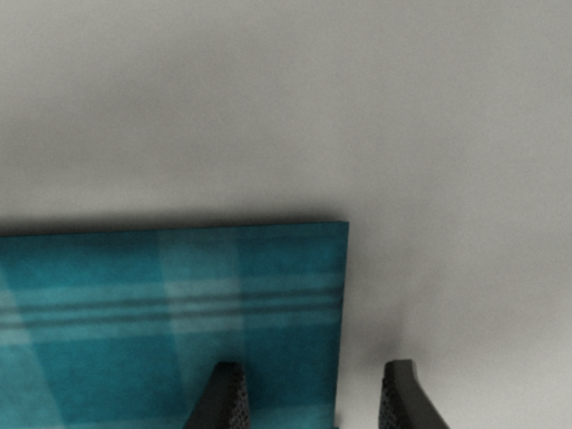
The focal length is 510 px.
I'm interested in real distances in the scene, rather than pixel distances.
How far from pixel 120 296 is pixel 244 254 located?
2.4 centimetres

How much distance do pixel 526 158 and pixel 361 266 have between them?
3.7 cm

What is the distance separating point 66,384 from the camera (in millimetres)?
109

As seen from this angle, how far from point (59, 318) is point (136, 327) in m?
0.014

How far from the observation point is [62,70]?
0.251ft

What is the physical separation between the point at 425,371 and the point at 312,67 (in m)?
0.081

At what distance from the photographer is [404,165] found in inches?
3.52

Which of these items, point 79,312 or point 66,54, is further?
point 79,312

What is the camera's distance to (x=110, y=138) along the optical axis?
0.273 ft

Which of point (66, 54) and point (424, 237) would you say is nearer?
point (66, 54)

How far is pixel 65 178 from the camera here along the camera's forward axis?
87mm

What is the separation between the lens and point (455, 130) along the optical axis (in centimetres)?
8.6

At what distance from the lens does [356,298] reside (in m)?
0.108

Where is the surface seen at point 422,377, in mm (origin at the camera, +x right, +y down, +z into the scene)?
(33, 40, 125)

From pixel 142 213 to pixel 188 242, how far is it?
0.033ft

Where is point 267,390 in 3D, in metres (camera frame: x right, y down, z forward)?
(-0.004, 0.039, 0.115)

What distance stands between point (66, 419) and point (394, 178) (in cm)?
8.7

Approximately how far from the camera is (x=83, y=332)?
0.330 feet

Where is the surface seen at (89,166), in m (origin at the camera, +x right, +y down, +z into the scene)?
(-0.032, -0.008, 0.086)

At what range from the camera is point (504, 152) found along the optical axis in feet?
0.292
